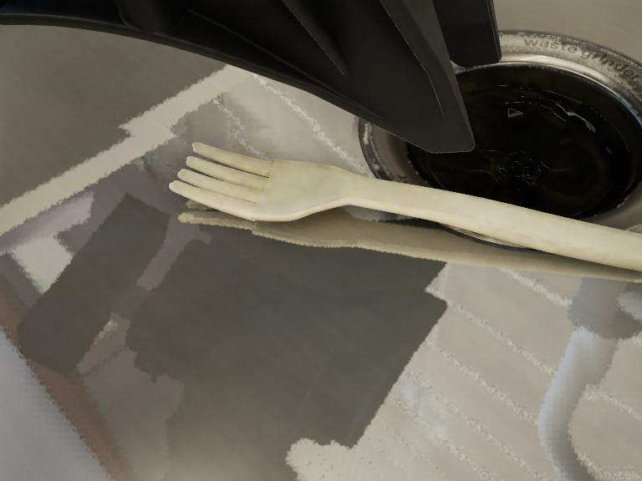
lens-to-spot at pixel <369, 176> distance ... 21.6 centimeters.
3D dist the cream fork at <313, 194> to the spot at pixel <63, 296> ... 7.7 centimeters.
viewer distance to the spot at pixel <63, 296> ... 18.9 centimeters.
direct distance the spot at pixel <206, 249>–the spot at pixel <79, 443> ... 6.4 centimeters.
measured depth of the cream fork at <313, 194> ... 20.1 centimeters.
